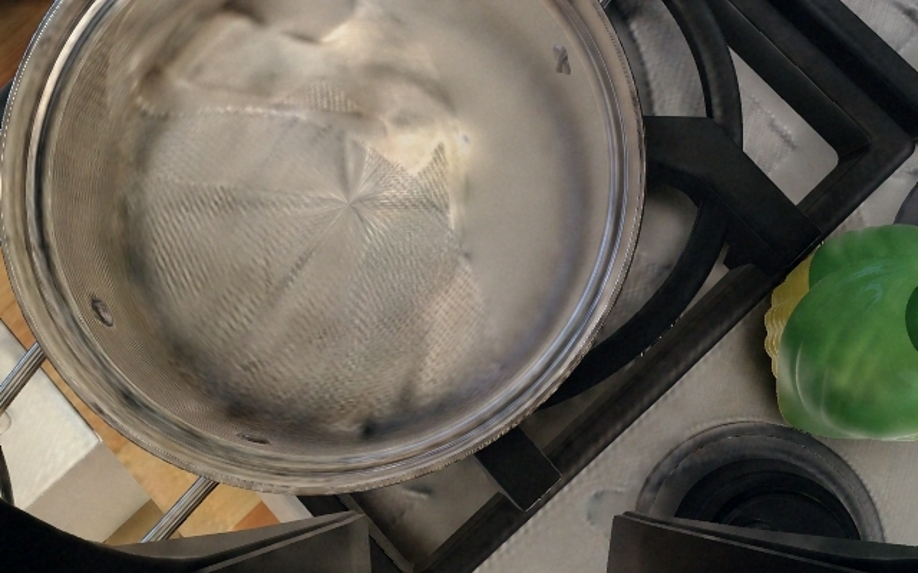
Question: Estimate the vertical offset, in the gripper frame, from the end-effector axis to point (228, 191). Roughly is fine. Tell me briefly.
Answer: About 2 cm up.

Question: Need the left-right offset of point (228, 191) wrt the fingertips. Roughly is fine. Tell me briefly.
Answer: I'd say 5 cm to the left.

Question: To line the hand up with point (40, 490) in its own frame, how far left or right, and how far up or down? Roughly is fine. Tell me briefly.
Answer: Shift 9 cm to the left and 5 cm down.

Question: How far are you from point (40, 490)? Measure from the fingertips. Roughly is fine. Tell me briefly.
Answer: The fingertips are 12 cm from point (40, 490).

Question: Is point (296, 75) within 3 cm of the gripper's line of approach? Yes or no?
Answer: no

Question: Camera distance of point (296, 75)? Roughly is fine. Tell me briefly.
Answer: Approximately 16 cm.

